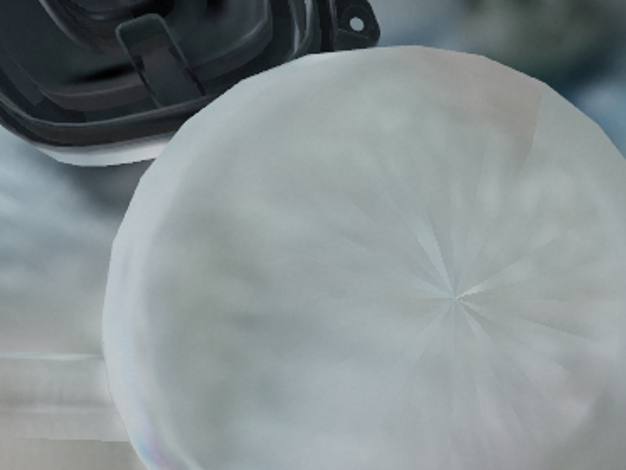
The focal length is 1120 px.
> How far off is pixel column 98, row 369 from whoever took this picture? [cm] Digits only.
28.5
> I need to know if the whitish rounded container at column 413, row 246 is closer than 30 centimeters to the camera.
Yes
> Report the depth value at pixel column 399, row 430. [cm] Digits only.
17.5
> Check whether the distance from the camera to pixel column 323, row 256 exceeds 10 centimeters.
Yes
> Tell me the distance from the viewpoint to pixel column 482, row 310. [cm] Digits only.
17.7
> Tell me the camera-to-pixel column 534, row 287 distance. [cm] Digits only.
18.1
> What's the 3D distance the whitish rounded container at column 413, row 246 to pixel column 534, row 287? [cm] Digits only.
2.0
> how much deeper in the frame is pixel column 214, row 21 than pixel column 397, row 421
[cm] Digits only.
13.6
